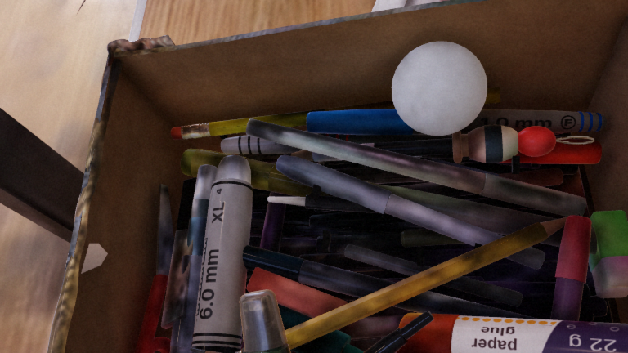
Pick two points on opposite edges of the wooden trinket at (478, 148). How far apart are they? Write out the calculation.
Physical size ≈ 1.5 cm
Edges: (475, 128), (480, 161)
Size in pixels = sqrt((480 - 475)^2 + (161 - 128)^2) = 33 px
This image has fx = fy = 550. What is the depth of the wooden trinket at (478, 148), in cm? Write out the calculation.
Distance = focal length * physical size / size in pixels = 550 * 1.5 / 33 = 25.0 cm
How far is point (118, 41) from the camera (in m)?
0.250
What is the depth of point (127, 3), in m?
1.570
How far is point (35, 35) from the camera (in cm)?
159.3
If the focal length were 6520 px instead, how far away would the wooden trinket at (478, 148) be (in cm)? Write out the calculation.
Distance = focal length * physical size / size in pixels = 6520 * 1.5 / 33 = 296.4 cm
